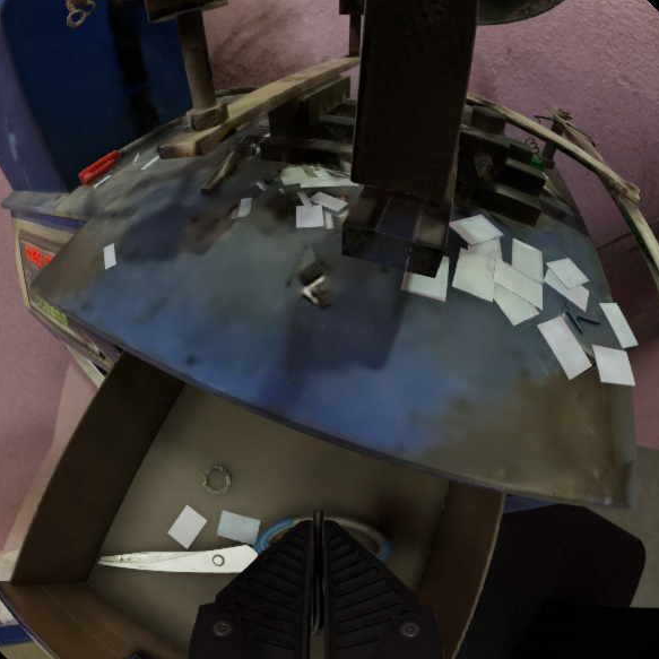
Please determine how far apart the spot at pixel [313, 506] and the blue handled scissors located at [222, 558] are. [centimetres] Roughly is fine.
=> 7 cm
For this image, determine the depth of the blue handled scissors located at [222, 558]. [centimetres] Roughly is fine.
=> 16 cm
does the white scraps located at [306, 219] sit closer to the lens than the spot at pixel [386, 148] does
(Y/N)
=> N
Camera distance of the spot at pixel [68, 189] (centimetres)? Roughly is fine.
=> 18 cm
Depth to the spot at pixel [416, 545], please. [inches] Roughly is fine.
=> 7 in
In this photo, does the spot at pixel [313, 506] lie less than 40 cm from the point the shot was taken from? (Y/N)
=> Y
